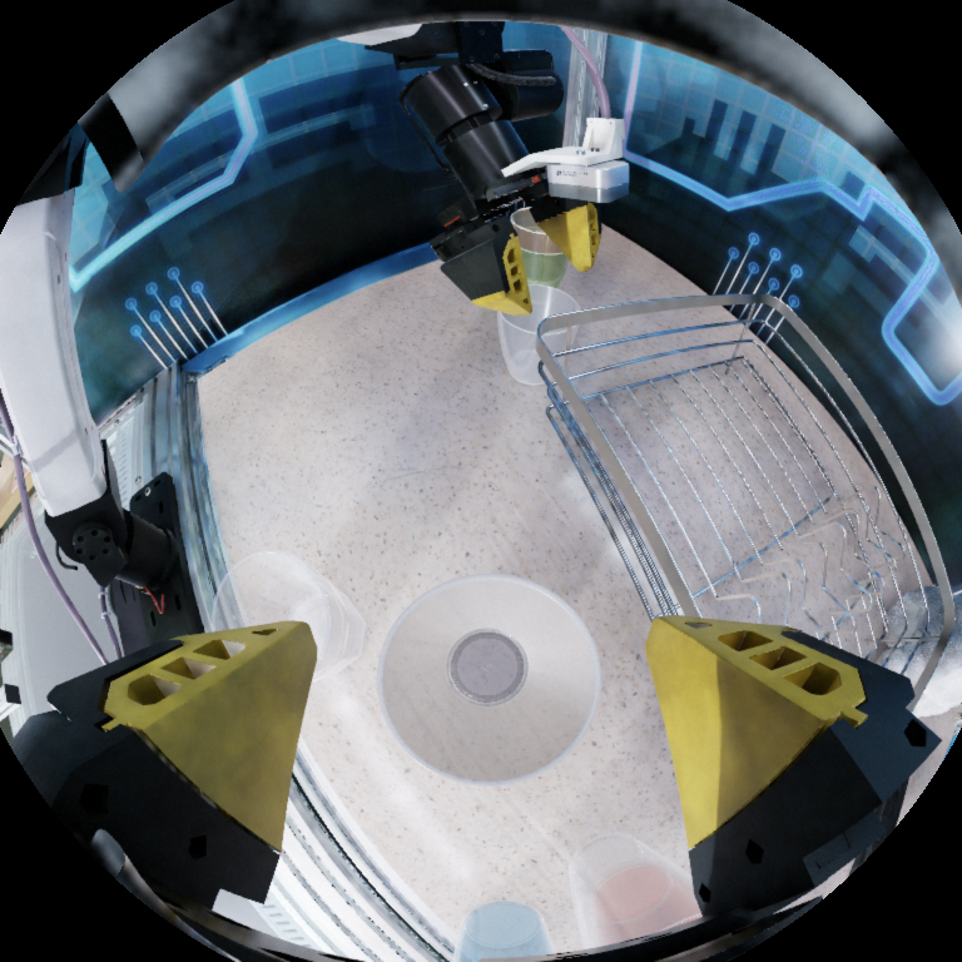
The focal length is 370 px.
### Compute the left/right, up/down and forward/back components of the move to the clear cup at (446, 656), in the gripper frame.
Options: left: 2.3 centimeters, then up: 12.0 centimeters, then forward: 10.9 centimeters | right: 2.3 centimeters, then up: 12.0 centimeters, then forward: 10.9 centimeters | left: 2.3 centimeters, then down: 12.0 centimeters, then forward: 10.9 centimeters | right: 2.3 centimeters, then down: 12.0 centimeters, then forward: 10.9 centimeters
left: 2.3 centimeters, then down: 12.0 centimeters, then forward: 10.9 centimeters

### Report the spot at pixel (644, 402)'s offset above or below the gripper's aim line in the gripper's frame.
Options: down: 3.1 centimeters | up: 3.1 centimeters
up: 3.1 centimeters

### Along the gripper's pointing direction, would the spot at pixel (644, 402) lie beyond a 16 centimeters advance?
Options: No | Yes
Yes

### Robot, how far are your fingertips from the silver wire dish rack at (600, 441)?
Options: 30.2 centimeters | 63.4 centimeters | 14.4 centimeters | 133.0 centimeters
14.4 centimeters

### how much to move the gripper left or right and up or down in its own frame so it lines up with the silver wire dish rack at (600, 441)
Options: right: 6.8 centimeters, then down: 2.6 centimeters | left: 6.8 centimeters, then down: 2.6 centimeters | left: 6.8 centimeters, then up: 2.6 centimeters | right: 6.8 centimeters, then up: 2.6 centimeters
right: 6.8 centimeters, then up: 2.6 centimeters

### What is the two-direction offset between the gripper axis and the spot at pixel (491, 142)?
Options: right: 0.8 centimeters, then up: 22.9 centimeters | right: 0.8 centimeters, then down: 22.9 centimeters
right: 0.8 centimeters, then up: 22.9 centimeters

